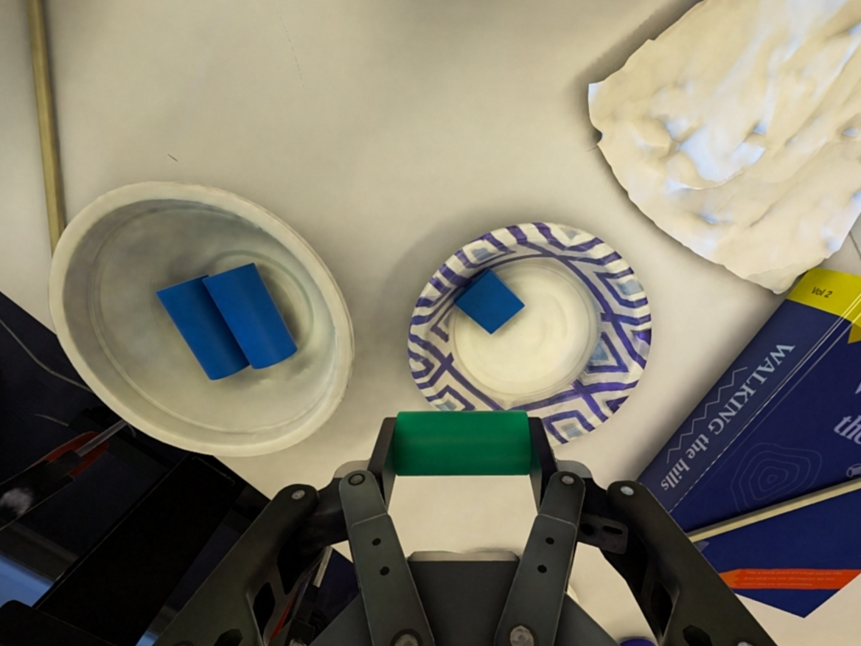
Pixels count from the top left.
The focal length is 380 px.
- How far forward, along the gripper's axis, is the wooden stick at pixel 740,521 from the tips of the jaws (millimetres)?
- 54 mm forward.
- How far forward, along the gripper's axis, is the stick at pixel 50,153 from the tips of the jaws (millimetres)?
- 92 mm forward.
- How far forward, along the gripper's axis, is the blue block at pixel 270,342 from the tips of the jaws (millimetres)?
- 64 mm forward.
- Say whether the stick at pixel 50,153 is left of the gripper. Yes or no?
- yes
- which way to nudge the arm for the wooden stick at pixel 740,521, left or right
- Should be right.
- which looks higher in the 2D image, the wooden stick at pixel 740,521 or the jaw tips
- In the 2D image, the jaw tips appear higher than the wooden stick at pixel 740,521.
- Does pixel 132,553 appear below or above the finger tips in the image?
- Pixel 132,553 appears below the finger tips in the image.
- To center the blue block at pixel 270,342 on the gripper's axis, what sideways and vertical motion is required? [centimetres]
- Aligning the claw with the blue block at pixel 270,342 in gripper coordinates takes 11.7 cm to the left and 2.0 cm up.
